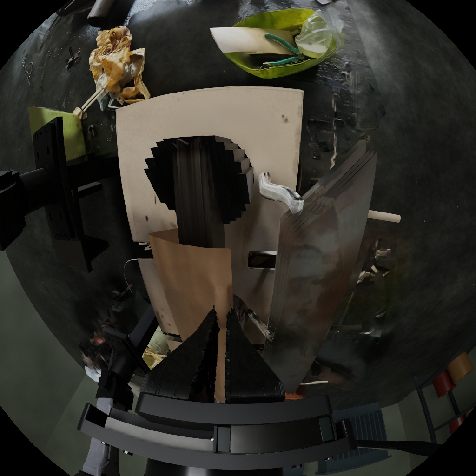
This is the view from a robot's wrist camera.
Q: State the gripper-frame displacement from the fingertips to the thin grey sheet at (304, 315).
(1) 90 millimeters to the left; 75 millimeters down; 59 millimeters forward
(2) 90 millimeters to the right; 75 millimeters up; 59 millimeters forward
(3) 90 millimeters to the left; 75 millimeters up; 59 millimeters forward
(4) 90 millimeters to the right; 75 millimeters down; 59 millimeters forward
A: 4
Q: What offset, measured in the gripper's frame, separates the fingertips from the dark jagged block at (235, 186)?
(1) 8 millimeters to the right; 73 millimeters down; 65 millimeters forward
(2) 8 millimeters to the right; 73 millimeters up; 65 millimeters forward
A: 2
